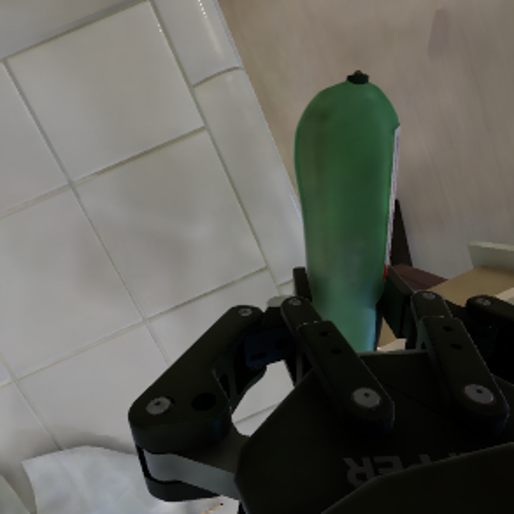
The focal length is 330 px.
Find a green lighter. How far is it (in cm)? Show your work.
Position in the image: (360, 193)
Edge pixels: (301, 210), (392, 210)
Apparent size = 392 - 301 = 91 px
Physical size ≈ 3.8 cm
Depth = focal length * physical size / apparent size = 330 * 3.8 / 91 = 13.8 cm
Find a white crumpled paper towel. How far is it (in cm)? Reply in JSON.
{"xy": [92, 492], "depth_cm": 25.6}
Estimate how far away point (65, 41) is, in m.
0.220
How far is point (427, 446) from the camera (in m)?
0.069
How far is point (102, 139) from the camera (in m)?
0.232
